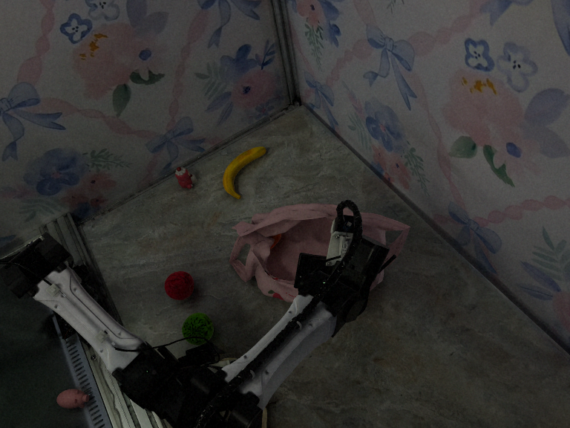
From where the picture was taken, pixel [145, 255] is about 1198 mm away.
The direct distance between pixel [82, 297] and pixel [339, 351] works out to 516 mm.
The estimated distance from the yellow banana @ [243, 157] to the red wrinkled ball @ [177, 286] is 411 mm.
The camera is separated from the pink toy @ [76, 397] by 972 mm.
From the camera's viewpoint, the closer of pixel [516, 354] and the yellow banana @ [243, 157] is pixel [516, 354].
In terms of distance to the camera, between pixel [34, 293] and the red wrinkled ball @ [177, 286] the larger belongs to the red wrinkled ball @ [177, 286].
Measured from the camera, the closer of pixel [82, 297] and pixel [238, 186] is pixel [82, 297].
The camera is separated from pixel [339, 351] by 984 mm.
